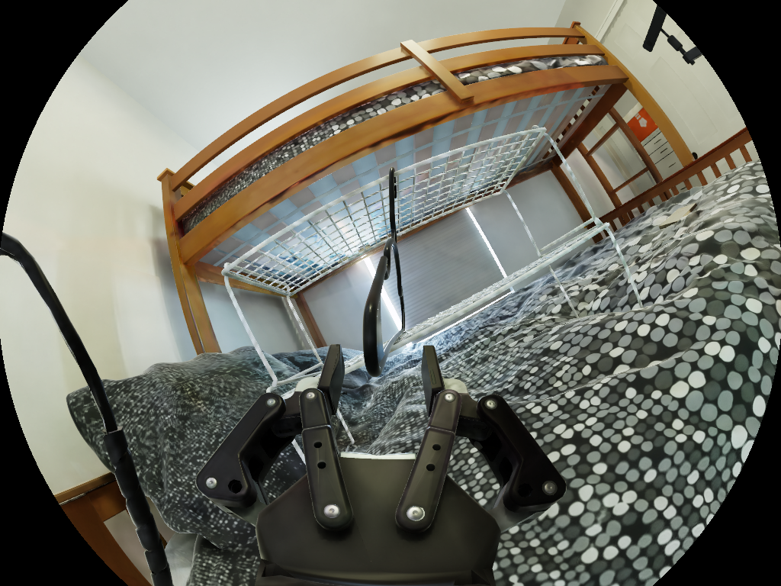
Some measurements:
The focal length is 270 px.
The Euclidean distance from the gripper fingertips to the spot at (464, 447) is twenty centimetres.
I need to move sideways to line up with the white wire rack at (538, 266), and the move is nineteen centimetres to the right.
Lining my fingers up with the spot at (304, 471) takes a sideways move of thirteen centimetres to the left.
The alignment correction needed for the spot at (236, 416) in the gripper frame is twenty-seven centimetres to the left and twenty-seven centimetres down.
